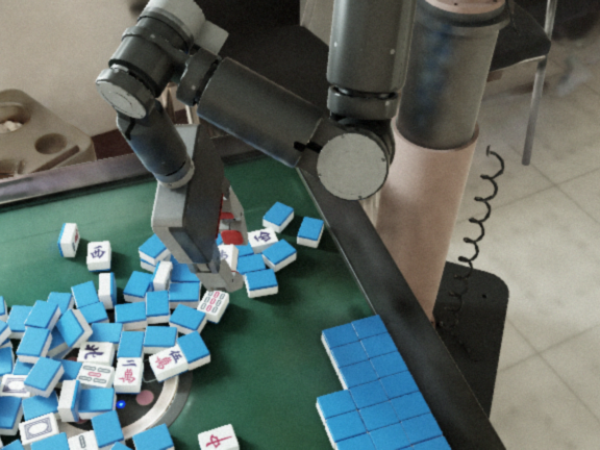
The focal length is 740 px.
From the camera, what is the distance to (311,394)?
1029 millimetres

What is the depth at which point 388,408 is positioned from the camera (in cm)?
99.3

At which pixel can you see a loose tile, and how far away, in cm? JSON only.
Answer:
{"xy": [30, 346], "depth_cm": 101.3}

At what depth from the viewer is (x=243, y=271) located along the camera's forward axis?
1.15 metres

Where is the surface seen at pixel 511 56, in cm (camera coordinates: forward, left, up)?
(220.2, -61.9, 49.2)

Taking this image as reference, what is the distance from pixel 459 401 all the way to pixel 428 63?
532 mm

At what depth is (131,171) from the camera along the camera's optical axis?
1326 millimetres

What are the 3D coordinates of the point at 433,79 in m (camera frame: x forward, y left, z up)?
(1.215, -0.217, 0.236)

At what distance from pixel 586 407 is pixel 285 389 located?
1.19m

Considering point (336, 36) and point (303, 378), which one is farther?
point (303, 378)

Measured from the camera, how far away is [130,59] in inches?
27.62

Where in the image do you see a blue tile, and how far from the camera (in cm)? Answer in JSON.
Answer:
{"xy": [309, 235], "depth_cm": 121.2}

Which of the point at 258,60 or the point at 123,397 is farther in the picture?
the point at 258,60

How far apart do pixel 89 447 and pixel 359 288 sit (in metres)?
0.47

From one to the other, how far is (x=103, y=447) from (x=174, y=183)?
0.36 m

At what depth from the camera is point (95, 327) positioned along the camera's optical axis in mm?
1067

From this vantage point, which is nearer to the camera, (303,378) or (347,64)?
(347,64)

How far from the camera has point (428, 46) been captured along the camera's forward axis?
3.883 ft

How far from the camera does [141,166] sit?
133.7 cm
